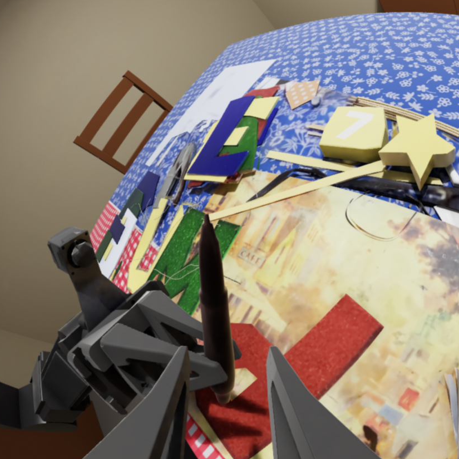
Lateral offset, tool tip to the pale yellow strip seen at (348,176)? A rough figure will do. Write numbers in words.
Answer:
right: thirteen centimetres
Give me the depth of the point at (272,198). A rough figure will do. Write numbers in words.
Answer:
thirty-one centimetres
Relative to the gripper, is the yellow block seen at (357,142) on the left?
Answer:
nope
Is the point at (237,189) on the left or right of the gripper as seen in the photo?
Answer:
right
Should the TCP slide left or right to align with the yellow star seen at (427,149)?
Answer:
right
